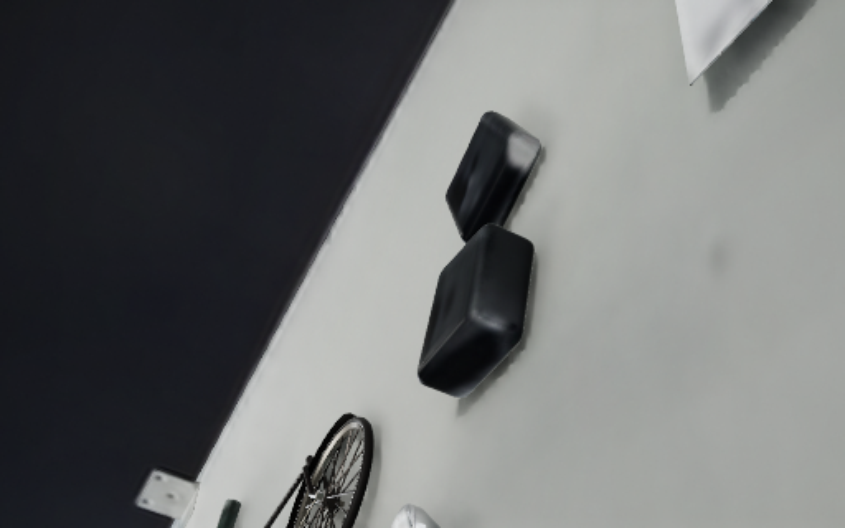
Figure out the length of the black box at x=482, y=324.
[a] 5.1 cm
[b] 10.2 cm
a

ok so the black box at x=482, y=324 and the black bicycle model, which one is further away from the camera in this shot
[a] the black box
[b] the black bicycle model
b

